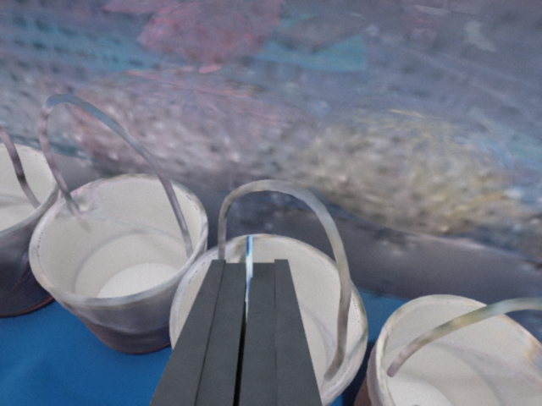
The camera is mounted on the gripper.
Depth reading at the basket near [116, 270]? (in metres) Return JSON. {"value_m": 0.214}
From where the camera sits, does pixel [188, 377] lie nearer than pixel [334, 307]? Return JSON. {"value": true}
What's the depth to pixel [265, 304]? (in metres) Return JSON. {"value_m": 0.102}
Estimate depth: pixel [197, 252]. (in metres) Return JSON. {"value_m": 0.156}
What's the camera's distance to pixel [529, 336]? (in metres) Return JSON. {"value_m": 0.140}
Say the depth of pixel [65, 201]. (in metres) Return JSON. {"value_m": 0.170}
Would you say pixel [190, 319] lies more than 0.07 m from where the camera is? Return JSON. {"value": true}
